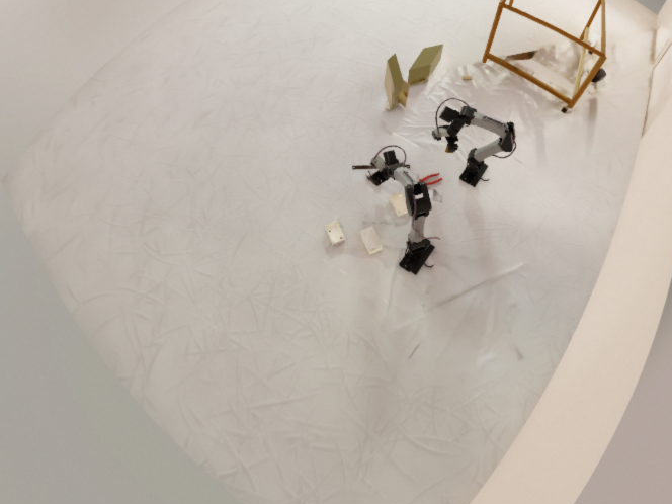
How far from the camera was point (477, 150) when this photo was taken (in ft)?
5.84

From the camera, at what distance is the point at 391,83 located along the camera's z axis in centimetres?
199.8

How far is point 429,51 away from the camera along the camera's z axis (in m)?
2.11

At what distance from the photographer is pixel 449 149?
1733mm

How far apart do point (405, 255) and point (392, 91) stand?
1.00 m

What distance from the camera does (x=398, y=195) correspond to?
1.91 m

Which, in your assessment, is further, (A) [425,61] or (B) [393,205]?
(A) [425,61]

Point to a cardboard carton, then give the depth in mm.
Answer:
[394, 83], 1942 mm

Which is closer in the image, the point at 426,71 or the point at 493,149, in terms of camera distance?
the point at 493,149

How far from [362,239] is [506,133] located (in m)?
0.88

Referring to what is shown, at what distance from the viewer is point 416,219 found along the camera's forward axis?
1497 millimetres

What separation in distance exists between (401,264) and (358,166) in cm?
61.8

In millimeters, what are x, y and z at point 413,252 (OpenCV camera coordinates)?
(369, 3, 1715)

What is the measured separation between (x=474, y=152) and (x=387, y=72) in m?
0.77

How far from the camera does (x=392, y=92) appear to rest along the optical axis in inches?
78.92

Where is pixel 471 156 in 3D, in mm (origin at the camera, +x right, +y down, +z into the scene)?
(713, -509, 1800)

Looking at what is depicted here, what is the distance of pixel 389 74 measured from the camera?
201.9 centimetres

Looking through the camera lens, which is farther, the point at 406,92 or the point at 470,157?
the point at 406,92
